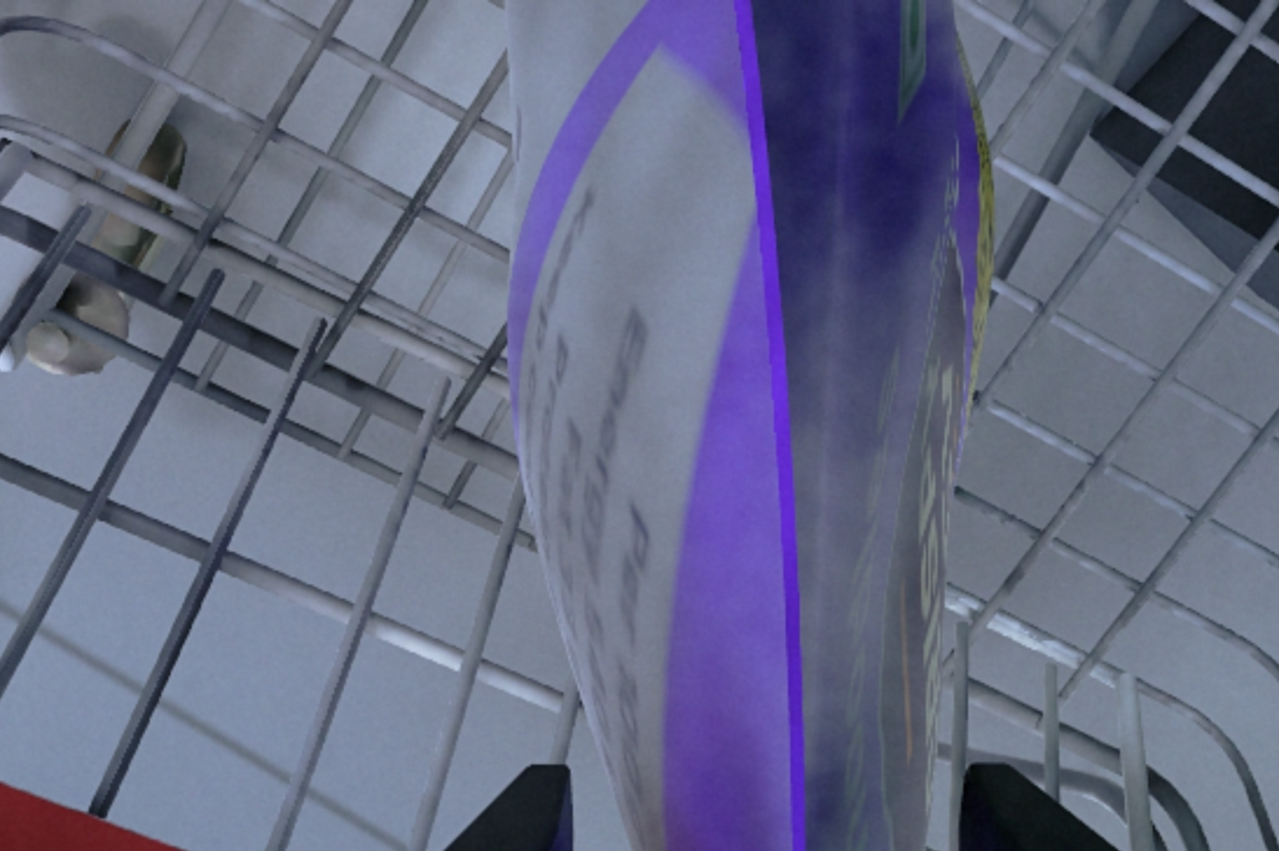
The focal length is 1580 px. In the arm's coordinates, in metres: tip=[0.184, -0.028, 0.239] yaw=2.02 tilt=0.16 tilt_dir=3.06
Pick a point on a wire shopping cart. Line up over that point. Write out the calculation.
Wire shopping cart: pixel (19, 840)
Spot straight below the gripper: (636, 221)
Gap right in the image: about -0.109 m
Gap up in the image: about -0.068 m
Image right, in the arm's axes = (cos(yaw), sin(yaw)) = (cos(2.02), sin(2.02)) = (-0.434, 0.901)
Image up, in the arm's axes = (-sin(yaw), cos(yaw)) = (-0.901, -0.434)
Move = gap right * image right + gap up * image up = -0.109 * (-0.434, 0.901) + (-0.068) * (-0.901, -0.434) = (0.109, -0.069) m
New position = tip + move = (0.184, -0.028) + (0.109, -0.069) = (0.293, -0.097) m
Distance to move = sqrt(0.109^2 + (-0.069)^2) = 0.129 m
Lined up before the move (within 0.02 m)? 0.129 >= 0.02, so no
